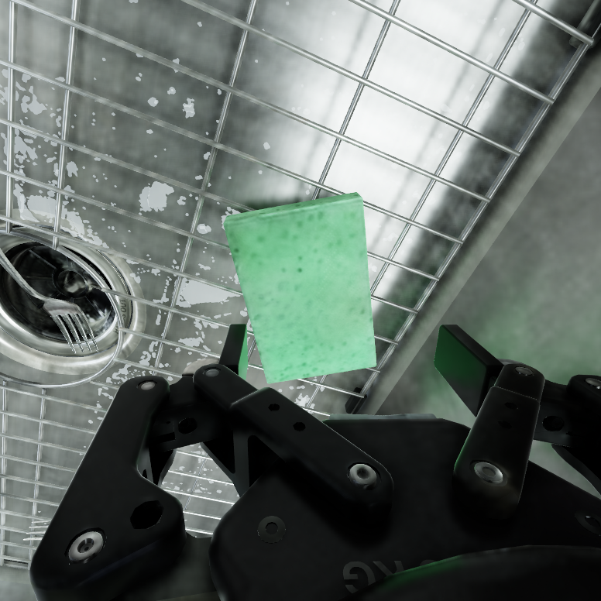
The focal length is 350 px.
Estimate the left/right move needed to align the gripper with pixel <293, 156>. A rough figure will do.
0.02 m left.

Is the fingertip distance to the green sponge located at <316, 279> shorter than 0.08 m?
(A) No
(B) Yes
(B) Yes

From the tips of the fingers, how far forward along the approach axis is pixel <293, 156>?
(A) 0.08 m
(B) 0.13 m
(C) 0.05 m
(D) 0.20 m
(A) 0.08 m

